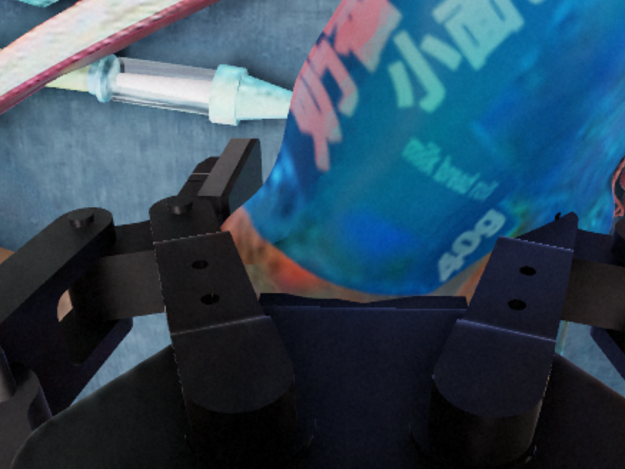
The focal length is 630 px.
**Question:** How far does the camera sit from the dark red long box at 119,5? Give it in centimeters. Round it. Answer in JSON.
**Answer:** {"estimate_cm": 28}

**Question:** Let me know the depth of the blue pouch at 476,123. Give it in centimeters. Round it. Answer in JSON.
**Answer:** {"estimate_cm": 8}

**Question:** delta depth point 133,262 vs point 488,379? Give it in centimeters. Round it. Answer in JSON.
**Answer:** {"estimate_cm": 5}

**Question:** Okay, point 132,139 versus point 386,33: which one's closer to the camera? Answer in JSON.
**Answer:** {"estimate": "point 386,33"}

